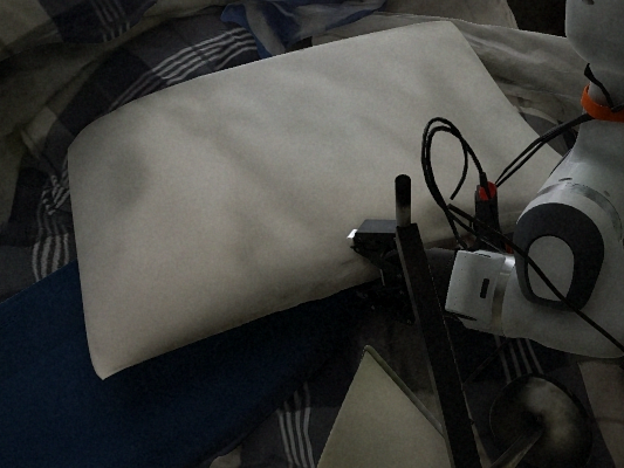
Which is farther away in this picture, pixel (509, 46) or pixel (534, 9)?
pixel (534, 9)
Verify: pixel (184, 186) has smaller depth from the camera than pixel (526, 50). True or false?
True.
Next: pixel (591, 302) or pixel (228, 273), which is closer to the camera?
pixel (591, 302)
What is the distance between the camera and pixel (328, 427)? Measure in inches.
38.9
Quick check: how far is pixel (509, 46) from pixel (184, 186)? Measure in inches.
25.0
